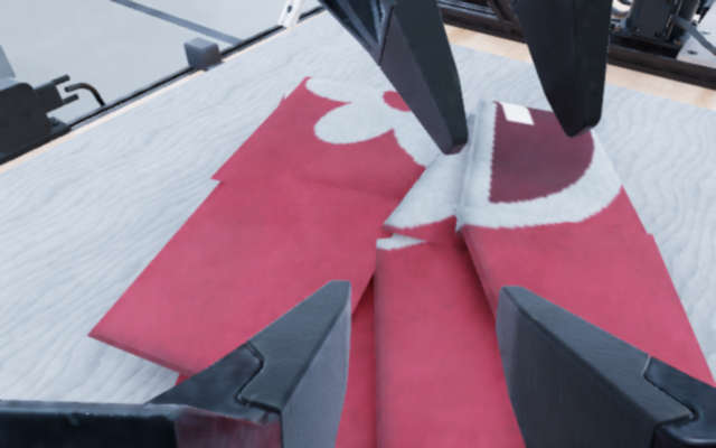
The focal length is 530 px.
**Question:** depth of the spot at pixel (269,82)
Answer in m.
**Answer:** 0.361 meters

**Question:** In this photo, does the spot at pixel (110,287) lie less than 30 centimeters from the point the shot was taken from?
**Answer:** yes

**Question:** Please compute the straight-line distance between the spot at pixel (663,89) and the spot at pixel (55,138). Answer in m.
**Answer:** 0.552 meters

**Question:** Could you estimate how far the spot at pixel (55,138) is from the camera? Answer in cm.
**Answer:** 45.6 centimeters

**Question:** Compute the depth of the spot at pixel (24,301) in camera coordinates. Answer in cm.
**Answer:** 22.0 centimeters

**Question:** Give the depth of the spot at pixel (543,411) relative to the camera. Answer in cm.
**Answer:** 8.1 centimeters

